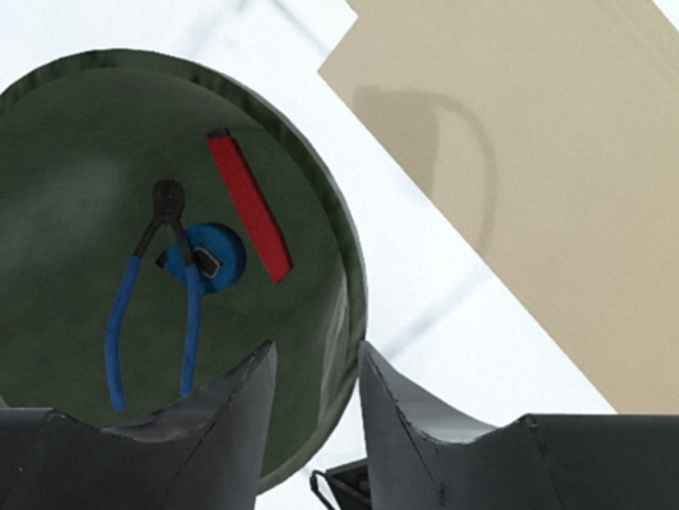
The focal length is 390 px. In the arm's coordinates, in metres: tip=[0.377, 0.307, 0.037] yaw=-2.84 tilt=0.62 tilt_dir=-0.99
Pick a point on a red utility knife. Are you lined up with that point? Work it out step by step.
Red utility knife: pixel (241, 182)
Where the gripper would land if lowered straight down: (347, 289)
Offset right in the image: about -0.111 m
Offset up in the image: about 0.060 m
Image right, in the arm's axes = (cos(yaw), sin(yaw)) = (cos(-2.84), sin(-2.84)) = (-0.955, -0.297)
Image up, in the arm's axes = (-sin(yaw), cos(yaw)) = (0.297, -0.955)
Move = offset right * image right + offset up * image up = -0.111 * (-0.955, -0.297) + 0.060 * (0.297, -0.955) = (0.124, -0.024) m
Goal = tip + move = (0.377, 0.307) + (0.124, -0.024) = (0.501, 0.283) m
Length of the move = sqrt(0.124^2 + (-0.024)^2) = 0.126 m
Lined up (within 0.02 m)? 0.126 >= 0.02, so no
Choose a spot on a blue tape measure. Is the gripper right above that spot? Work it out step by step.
Blue tape measure: pixel (210, 262)
Where the gripper would land if lowered straight down: (347, 289)
Offset right in the image: about -0.138 m
Offset up in the image: about -0.008 m, ignoring height (the point only appears above the landing spot because of the viewpoint)
Image right, in the arm's axes = (cos(yaw), sin(yaw)) = (cos(-2.84), sin(-2.84)) = (-0.955, -0.297)
Image up, in the arm's axes = (-sin(yaw), cos(yaw)) = (0.297, -0.955)
Move = offset right * image right + offset up * image up = -0.138 * (-0.955, -0.297) + (-0.008) * (0.297, -0.955) = (0.129, 0.049) m
Goal = tip + move = (0.377, 0.307) + (0.129, 0.049) = (0.506, 0.356) m
Length of the move = sqrt(0.129^2 + 0.049^2) = 0.138 m
Lined up (within 0.02 m)? 0.138 >= 0.02, so no
